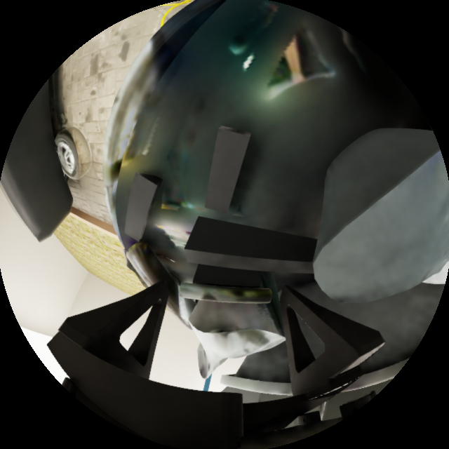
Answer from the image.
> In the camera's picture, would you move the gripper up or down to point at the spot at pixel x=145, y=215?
up
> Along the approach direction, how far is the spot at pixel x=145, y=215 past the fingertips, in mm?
22
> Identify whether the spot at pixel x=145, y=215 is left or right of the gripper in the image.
left
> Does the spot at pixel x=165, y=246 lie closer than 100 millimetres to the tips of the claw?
Yes
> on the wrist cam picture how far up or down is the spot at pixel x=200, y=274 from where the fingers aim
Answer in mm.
up 8
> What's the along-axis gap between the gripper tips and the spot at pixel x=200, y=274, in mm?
9
